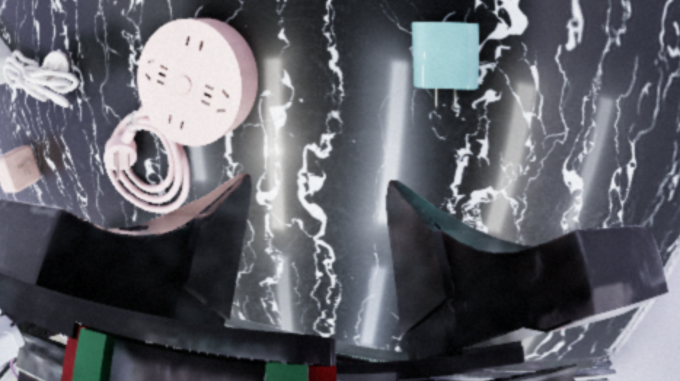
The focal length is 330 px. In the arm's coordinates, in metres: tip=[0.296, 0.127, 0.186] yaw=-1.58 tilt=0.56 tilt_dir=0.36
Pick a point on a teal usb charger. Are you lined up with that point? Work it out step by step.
Teal usb charger: at (453, 41)
Going straight down, the gripper lands at: (354, 115)
Error right in the image ≈ 0.061 m
Error up in the image ≈ 0.063 m
Image right, in the arm's axes = (cos(yaw), sin(yaw)) = (cos(-1.58), sin(-1.58)) = (-0.009, -1.000)
Image up, in the arm's axes = (-sin(yaw), cos(yaw)) = (1.000, -0.009)
Move = error right · image right + error up · image up = 0.061 · (-0.009, -1.000) + 0.063 · (1.000, -0.009) = (0.062, -0.062) m
Target = tip + move = (0.296, 0.127) + (0.062, -0.062) = (0.358, 0.065) m
Distance to move = √(0.062² + (-0.062)²) = 0.088 m
Lined up (within 0.02 m)? 0.088 ≥ 0.02, so no
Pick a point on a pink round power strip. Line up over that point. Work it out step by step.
Pink round power strip: at (176, 98)
Going straight down, the gripper lands at: (354, 115)
Error right in the image ≈ -0.134 m
Error up in the image ≈ 0.013 m
Image right, in the arm's axes = (cos(yaw), sin(yaw)) = (cos(-1.58), sin(-1.58)) = (-0.009, -1.000)
Image up, in the arm's axes = (-sin(yaw), cos(yaw)) = (1.000, -0.009)
Move = error right · image right + error up · image up = -0.134 · (-0.009, -1.000) + 0.013 · (1.000, -0.009) = (0.014, 0.134) m
Target = tip + move = (0.296, 0.127) + (0.014, 0.134) = (0.310, 0.261) m
Distance to move = √(0.014² + 0.134²) = 0.135 m
Lined up before the move (within 0.02 m)? 0.135 ≥ 0.02, so no
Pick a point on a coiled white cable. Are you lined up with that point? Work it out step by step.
Coiled white cable: at (29, 80)
Going straight down, the gripper lands at: (354, 115)
Error right in the image ≈ -0.345 m
Error up in the image ≈ 0.041 m
Image right, in the arm's axes = (cos(yaw), sin(yaw)) = (cos(-1.58), sin(-1.58)) = (-0.009, -1.000)
Image up, in the arm's axes = (-sin(yaw), cos(yaw)) = (1.000, -0.009)
Move = error right · image right + error up · image up = -0.345 · (-0.009, -1.000) + 0.041 · (1.000, -0.009) = (0.044, 0.345) m
Target = tip + move = (0.296, 0.127) + (0.044, 0.345) = (0.340, 0.472) m
Distance to move = √(0.044² + 0.345²) = 0.348 m
Lined up (within 0.02 m)? 0.348 ≥ 0.02, so no
